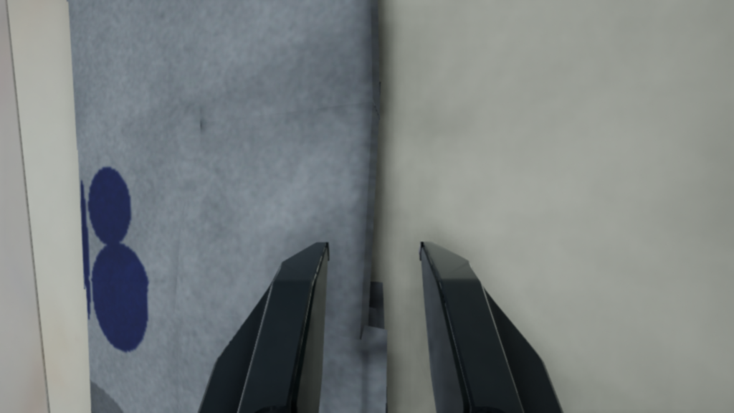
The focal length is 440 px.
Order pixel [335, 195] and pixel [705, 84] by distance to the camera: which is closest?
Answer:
pixel [705, 84]
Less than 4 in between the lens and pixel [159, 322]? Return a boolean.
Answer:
false
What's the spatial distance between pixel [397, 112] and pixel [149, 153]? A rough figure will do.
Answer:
4 in
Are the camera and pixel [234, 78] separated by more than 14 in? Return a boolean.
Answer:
false
